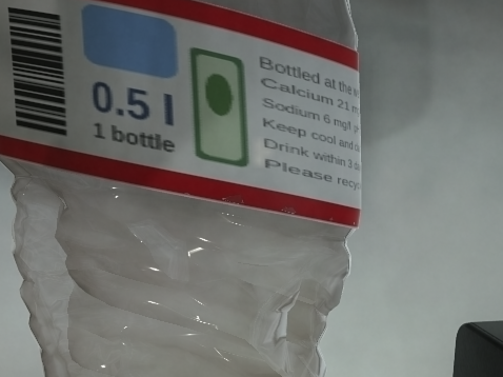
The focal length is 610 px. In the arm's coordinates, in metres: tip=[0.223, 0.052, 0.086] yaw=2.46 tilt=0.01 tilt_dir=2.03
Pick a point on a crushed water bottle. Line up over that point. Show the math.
Crushed water bottle: pixel (118, 66)
Spot straight below the gripper: (188, 333)
Gap right in the picture ~ -0.012 m
Gap up in the picture ~ 0.052 m
Picture right, in the arm's axes = (cos(yaw), sin(yaw)) = (cos(2.46), sin(2.46)) = (-0.777, 0.630)
Picture up, in the arm's axes = (-sin(yaw), cos(yaw)) = (-0.630, -0.777)
Move = gap right * picture right + gap up * picture up = -0.012 * (-0.777, 0.630) + 0.052 * (-0.630, -0.777) = (-0.023, -0.048) m
Goal = tip + move = (0.223, 0.052) + (-0.023, -0.048) = (0.200, 0.004) m
Distance to move = sqrt((-0.023)**2 + (-0.048)**2) = 0.053 m
Lined up already (within 0.02 m)? 0.053 >= 0.02, so no
